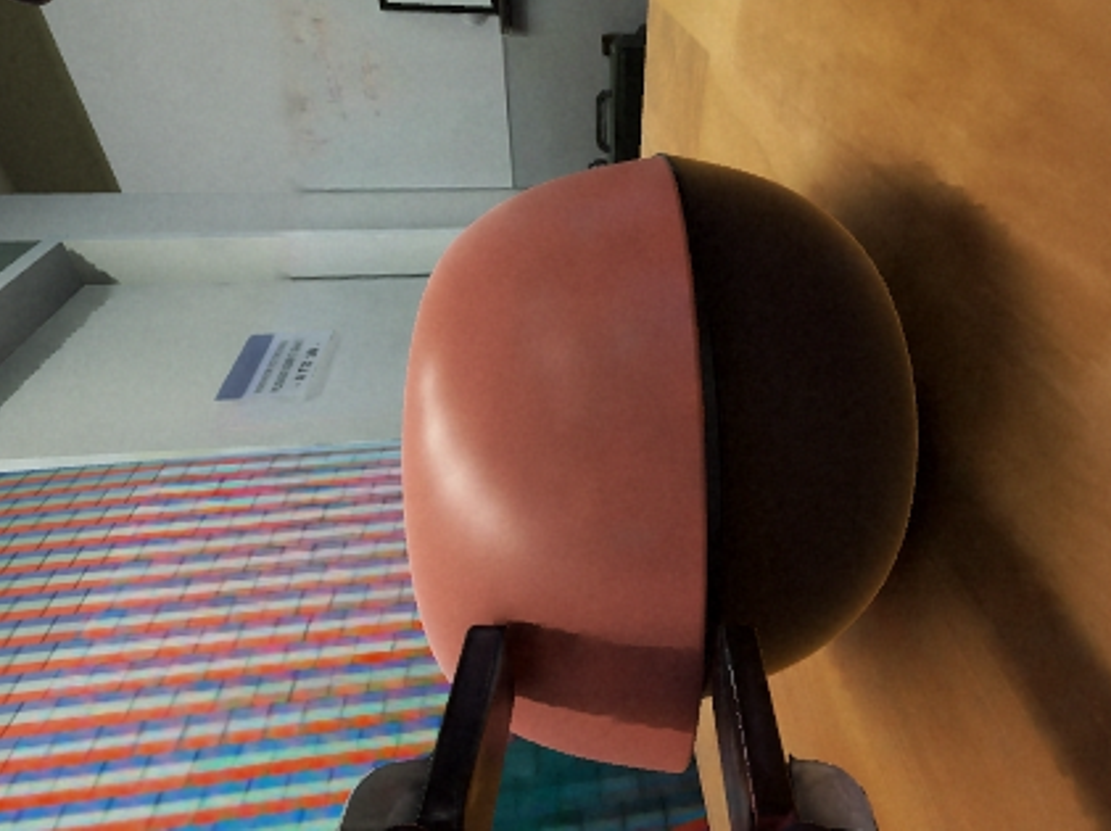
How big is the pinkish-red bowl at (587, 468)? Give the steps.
Actual size ≈ 12.7 cm
Opposite edges: (554, 180), (554, 749)
Size in the image = 749 - 180 = 569 px
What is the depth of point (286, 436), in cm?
143.6
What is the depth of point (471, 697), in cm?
11.2
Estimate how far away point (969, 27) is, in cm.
15.3
